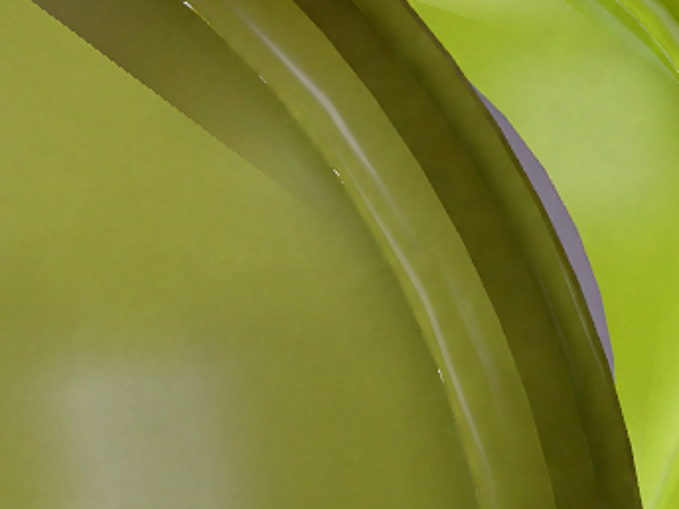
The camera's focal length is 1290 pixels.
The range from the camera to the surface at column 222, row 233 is 4.3 in.
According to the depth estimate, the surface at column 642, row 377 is 7.6 in from the camera.
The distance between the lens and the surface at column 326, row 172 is 4.0 in.
